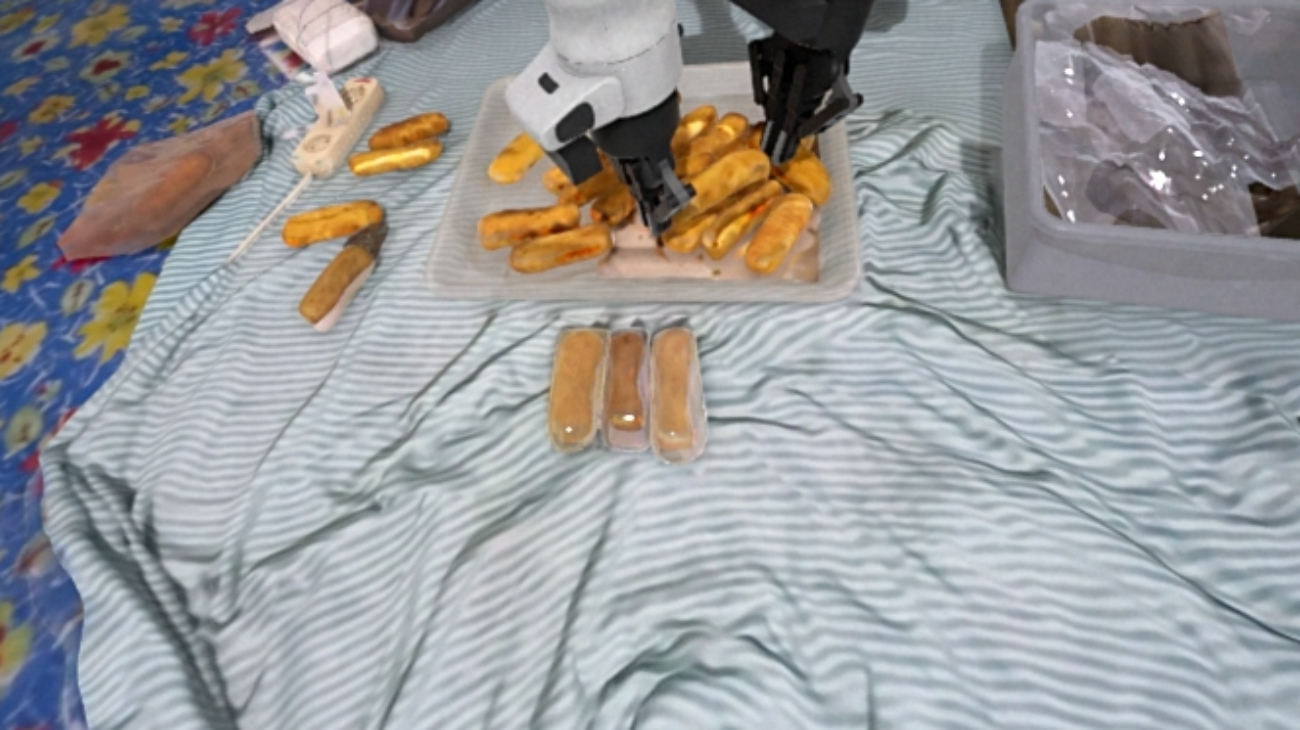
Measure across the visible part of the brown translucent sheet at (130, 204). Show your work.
Actual size ≈ 31.1 cm
Edge pixels: (59, 246), (260, 131)
Apparent size = √((260 − 59)² + (246 − 131)²) = 232 px
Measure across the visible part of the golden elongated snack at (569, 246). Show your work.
Actual size ≈ 11.7 cm
Edge pixels: (509, 262), (612, 235)
Apparent size = √((612 − 509)² + (262 − 235)²) = 106 px
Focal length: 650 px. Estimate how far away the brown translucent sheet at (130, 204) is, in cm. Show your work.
Distance from the camera = focal length × actual size ÷ apparent size = 650 × 31.1 ÷ 232 = 87.1 cm
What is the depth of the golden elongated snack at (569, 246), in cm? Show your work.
Distance from the camera = focal length × actual size ÷ apparent size = 650 × 11.7 ÷ 106 = 71.7 cm
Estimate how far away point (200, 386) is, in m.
0.693
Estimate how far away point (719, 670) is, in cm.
47.1
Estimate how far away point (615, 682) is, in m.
0.474
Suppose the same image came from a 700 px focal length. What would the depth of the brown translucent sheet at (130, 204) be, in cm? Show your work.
Distance from the camera = focal length × actual size ÷ apparent size = 700 × 31.1 ÷ 232 = 93.8 cm
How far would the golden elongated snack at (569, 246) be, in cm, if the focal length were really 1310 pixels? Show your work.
Distance from the camera = focal length × actual size ÷ apparent size = 1310 × 11.7 ÷ 106 = 144.6 cm
